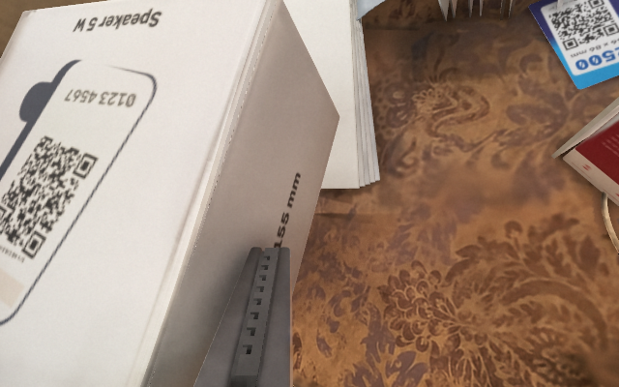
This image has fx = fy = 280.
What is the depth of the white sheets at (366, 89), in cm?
22.9
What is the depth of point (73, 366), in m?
0.065
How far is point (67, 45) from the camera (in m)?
0.100
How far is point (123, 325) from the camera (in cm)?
6.3
